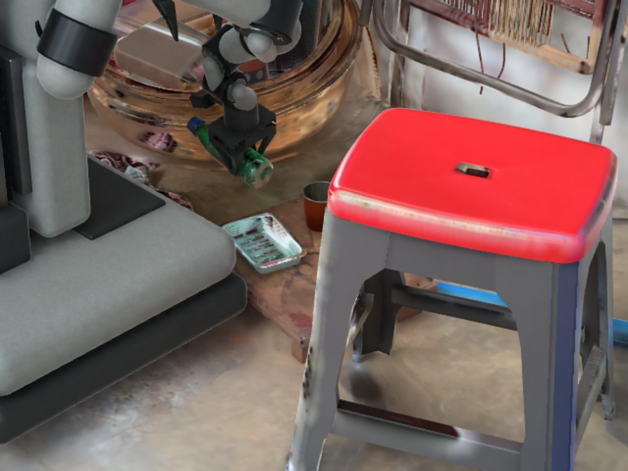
[request] In three-dimensional space, how far apart are the surface at <315, 219> and the woven folding chair at pixel <612, 45>? Give it in m.
[reply] Measured point to point, the surface at <315, 219> and the woven folding chair at pixel <612, 45> are 0.56 m apart.
[request] how far is it the light green soap dish at pixel <262, 226> to the surface at <605, 53>
Give it in m.
[reply] The 3D distance between the light green soap dish at pixel <262, 226> and the surface at <605, 53> comes to 0.63 m.
[request] Which is further off, the surface at <455, 451> or the woven folding chair at pixel <612, 45>?
[reply] Seen from the camera, of the surface at <455, 451> and the woven folding chair at pixel <612, 45> the further one is the woven folding chair at pixel <612, 45>.
